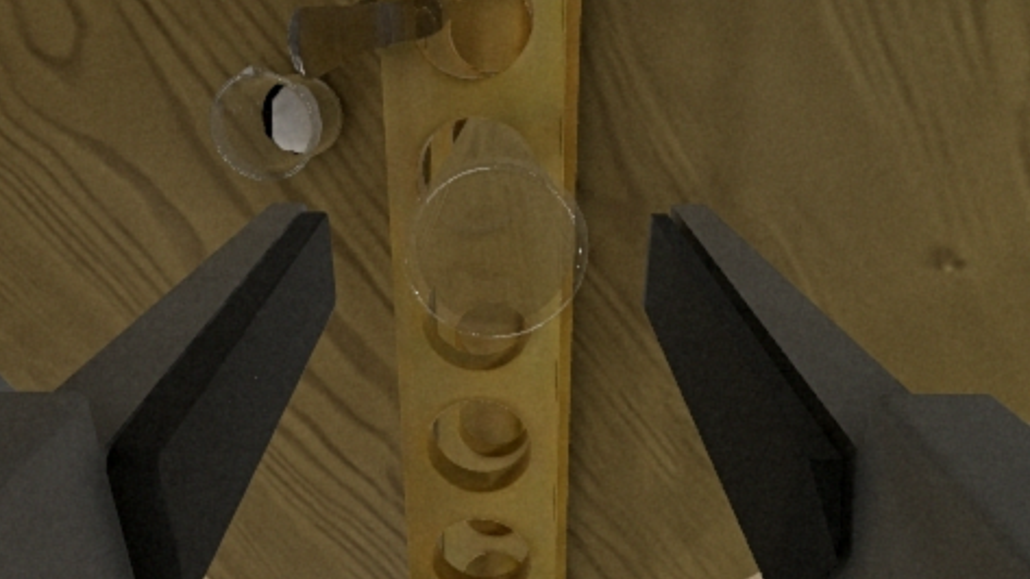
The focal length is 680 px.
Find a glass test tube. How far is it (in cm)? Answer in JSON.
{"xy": [506, 207], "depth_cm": 15.0}
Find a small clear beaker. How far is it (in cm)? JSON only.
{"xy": [264, 157], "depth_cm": 26.4}
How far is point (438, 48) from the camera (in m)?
0.225
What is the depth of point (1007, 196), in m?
0.290
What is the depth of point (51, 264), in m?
0.312
